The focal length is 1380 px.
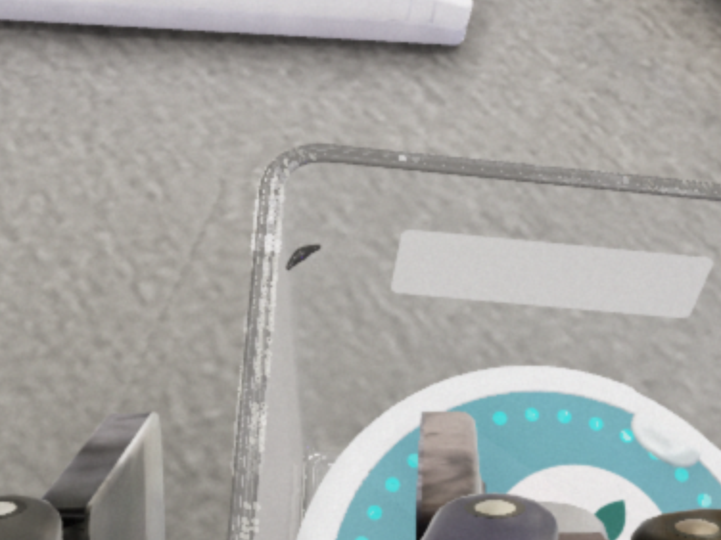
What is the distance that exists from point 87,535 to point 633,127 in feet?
0.70

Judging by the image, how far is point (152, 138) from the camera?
302 millimetres

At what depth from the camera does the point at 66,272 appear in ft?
0.91

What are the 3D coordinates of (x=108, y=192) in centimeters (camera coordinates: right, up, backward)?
(-5.3, 1.6, -29.1)

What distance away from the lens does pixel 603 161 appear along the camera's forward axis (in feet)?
1.03

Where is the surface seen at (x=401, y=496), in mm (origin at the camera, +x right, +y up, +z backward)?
(6, -34, -206)

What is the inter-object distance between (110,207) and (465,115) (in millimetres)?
85

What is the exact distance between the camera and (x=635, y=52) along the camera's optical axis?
336mm

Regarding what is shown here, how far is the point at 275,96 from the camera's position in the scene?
0.31m

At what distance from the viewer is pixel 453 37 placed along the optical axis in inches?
12.76

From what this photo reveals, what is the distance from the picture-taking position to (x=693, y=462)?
0.693ft

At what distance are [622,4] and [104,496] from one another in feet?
0.78

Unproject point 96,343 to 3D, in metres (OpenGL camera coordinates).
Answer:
(-0.051, -0.014, -0.270)

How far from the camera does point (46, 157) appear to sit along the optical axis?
29.5 centimetres

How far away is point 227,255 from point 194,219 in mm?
11

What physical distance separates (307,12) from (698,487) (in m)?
0.15

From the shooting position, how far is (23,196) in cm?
28.8
